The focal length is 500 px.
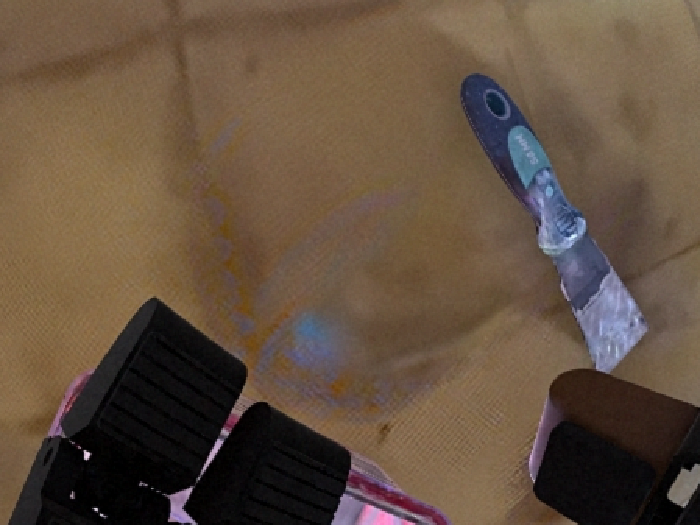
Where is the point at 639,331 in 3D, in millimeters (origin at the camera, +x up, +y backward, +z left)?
(-50, -285, -187)

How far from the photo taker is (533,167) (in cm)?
25.3

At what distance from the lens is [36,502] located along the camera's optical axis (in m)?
0.065

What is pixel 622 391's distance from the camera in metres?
0.082

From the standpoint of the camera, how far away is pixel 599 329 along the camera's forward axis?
0.906 ft

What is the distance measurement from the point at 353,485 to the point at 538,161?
0.621 ft

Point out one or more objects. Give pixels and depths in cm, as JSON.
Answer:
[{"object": "putty knife", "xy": [579, 260], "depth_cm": 27.3}]

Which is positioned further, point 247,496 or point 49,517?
point 247,496

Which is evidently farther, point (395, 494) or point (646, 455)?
point (395, 494)

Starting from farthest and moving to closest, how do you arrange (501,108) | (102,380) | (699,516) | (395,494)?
(501,108) > (395,494) > (102,380) > (699,516)

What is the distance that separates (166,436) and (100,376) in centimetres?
1.7

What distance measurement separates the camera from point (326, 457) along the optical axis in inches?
3.91

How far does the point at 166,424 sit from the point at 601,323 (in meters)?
0.270

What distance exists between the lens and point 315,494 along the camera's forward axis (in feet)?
0.305

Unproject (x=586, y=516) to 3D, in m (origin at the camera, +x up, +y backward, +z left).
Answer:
(-0.050, -0.078, -0.043)

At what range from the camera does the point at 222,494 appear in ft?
0.290

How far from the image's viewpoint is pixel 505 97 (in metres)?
0.250

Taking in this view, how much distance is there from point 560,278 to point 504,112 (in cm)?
10.1
